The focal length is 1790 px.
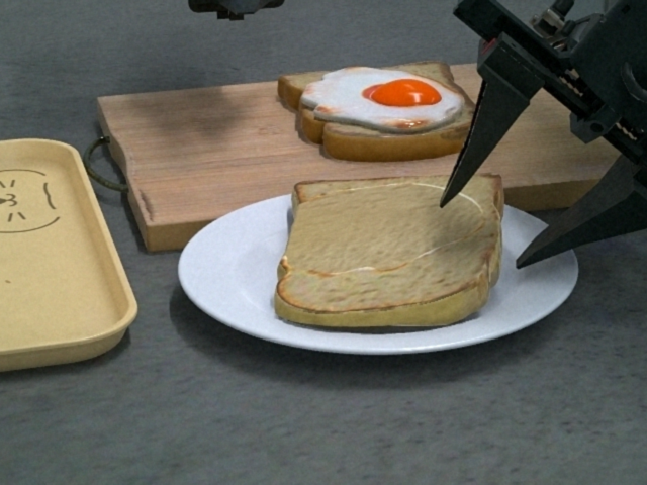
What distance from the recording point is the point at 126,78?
1.275 meters

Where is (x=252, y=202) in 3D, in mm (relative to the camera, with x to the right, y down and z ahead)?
(-40, -22, 1003)

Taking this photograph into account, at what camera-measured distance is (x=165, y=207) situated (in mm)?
998

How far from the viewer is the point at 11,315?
90.5 centimetres

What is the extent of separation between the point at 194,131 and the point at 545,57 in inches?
12.34

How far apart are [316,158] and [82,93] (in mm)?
248

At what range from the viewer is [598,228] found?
871 mm

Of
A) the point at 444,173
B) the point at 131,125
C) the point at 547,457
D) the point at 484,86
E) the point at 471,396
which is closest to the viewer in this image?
the point at 547,457

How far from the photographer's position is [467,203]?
93.9 centimetres

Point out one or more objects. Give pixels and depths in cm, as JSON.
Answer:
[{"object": "fried egg", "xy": [423, 110], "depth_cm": 107.0}, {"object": "bread slice", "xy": [329, 256], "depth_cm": 90.0}]

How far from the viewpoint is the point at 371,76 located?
3.703ft

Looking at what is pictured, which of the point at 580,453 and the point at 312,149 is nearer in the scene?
the point at 580,453

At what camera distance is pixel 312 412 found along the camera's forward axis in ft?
2.661

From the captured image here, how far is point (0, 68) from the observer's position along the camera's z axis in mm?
1303

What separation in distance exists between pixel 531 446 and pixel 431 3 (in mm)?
719

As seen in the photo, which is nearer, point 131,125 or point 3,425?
point 3,425

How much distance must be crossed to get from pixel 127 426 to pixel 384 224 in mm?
194

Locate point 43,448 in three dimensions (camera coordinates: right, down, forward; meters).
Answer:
(-0.123, 0.090, 0.786)
